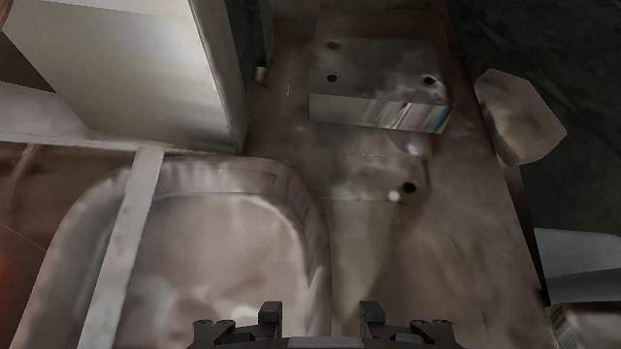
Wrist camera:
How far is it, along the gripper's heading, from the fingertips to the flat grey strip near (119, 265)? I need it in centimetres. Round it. about 3 centimetres
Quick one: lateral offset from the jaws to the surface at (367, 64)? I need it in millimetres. right 42 millimetres
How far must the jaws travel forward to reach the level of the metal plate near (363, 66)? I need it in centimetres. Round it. about 12 centimetres
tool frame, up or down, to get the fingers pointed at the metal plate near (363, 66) up
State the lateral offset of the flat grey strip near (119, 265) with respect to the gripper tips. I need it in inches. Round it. left 4 inches
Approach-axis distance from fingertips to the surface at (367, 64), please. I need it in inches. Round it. about 5 inches
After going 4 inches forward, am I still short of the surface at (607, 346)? no
